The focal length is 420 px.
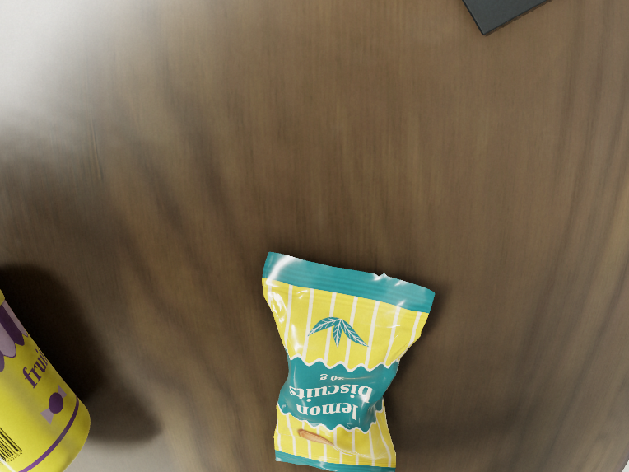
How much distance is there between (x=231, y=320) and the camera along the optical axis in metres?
0.177

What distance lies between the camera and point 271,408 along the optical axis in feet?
0.641

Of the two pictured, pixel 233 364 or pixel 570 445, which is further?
pixel 570 445

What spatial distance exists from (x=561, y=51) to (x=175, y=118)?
0.526 ft

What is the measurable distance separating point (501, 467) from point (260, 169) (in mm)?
239

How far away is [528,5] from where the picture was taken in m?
0.138

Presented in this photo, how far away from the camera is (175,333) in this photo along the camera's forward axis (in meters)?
0.178

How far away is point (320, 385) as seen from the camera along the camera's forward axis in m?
0.159

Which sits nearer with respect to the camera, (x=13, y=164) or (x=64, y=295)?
(x=13, y=164)

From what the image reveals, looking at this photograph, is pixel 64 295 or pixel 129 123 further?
pixel 64 295

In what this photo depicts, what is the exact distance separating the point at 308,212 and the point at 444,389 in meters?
0.117

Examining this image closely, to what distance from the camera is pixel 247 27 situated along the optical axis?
13.9 centimetres

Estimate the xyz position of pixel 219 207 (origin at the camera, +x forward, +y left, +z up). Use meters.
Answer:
(0.161, 0.037, 0.011)

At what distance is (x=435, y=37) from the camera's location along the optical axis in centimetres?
14.4

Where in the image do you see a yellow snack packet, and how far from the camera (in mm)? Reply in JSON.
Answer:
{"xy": [312, 303], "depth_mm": 159}

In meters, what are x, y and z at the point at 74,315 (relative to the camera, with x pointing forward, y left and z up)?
(0.171, 0.111, -0.035)

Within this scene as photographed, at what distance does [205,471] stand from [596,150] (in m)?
0.264

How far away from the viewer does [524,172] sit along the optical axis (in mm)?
164
